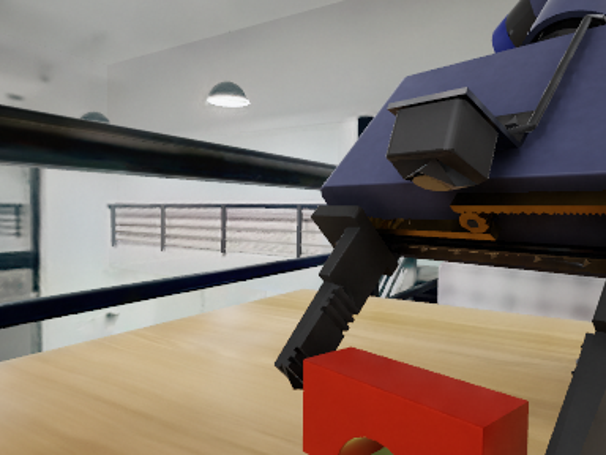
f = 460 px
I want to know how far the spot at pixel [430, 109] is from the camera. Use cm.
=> Roughly 14 centimeters.
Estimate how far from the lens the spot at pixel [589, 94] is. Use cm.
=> Roughly 15 centimeters.
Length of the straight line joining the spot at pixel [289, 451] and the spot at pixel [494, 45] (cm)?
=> Roughly 30 centimeters.
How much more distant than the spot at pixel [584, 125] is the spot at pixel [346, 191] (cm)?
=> Roughly 6 centimeters.
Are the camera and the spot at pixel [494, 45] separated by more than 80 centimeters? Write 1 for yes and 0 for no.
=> 0
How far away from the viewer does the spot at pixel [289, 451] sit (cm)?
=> Roughly 27 centimeters.
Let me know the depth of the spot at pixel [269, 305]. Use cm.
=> Roughly 68 centimeters.
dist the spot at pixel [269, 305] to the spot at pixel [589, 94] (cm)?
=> Roughly 57 centimeters.
